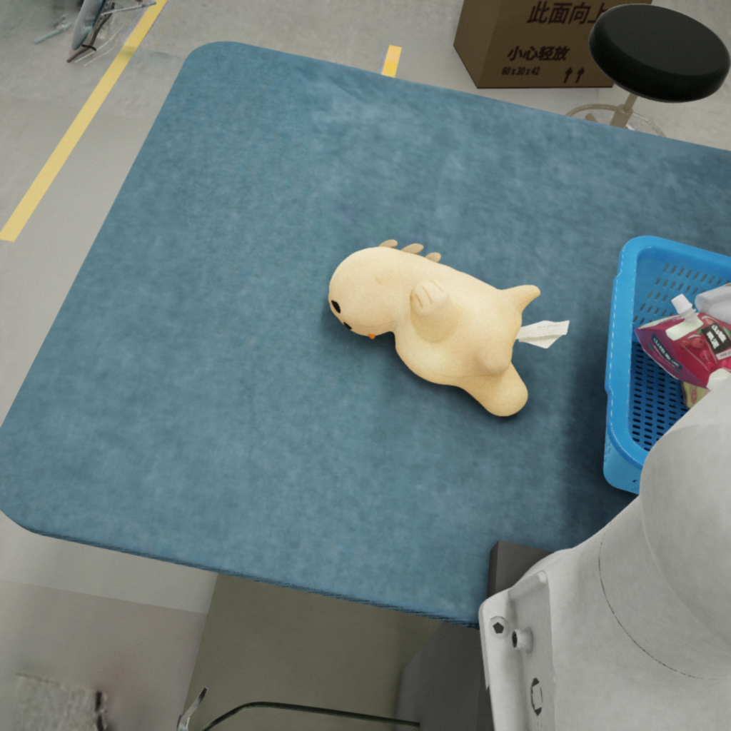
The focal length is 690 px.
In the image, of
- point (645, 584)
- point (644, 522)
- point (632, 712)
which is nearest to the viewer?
point (644, 522)

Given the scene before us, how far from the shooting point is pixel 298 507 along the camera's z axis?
59.0cm

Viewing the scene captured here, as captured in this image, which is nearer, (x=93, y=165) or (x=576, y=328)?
(x=576, y=328)

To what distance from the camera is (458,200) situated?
0.837 metres

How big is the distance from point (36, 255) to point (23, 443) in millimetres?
1216

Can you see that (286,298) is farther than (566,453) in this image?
Yes

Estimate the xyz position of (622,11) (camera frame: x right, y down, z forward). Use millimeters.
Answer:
(676, -933, 1813)

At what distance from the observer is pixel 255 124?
2.858 ft

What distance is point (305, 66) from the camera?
3.135 feet

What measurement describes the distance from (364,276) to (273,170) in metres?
0.262

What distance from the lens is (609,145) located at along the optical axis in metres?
0.938

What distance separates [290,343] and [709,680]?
447mm

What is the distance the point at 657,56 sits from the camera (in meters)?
1.708

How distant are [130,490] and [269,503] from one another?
0.117m

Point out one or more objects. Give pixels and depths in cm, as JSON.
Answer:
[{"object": "blue basket", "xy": [647, 259], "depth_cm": 68.3}, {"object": "stool", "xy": [694, 69], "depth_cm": 169.3}, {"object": "plush dinosaur", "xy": [462, 345], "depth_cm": 62.0}]

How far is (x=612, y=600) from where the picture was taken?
40.6 centimetres

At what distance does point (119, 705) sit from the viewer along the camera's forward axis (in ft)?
3.745

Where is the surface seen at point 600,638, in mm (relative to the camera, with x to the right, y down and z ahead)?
(144, 167, 421)
